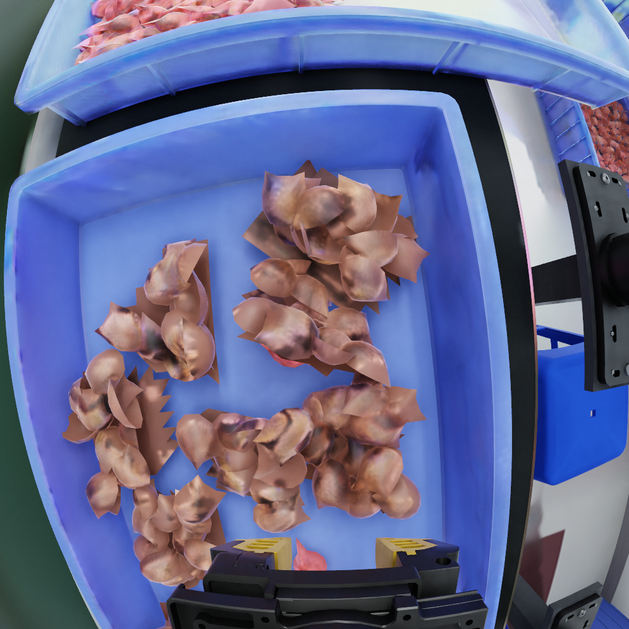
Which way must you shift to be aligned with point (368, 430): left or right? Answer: Easy: right.
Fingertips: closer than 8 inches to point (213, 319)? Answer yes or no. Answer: Yes.
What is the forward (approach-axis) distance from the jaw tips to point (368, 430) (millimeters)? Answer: Still 14 millimeters.
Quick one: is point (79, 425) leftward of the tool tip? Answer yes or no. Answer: Yes.
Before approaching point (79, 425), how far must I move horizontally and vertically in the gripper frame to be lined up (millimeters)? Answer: It's 171 millimeters left and 63 millimeters up.
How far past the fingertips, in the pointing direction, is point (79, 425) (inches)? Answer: 0.5 inches from the fingertips.
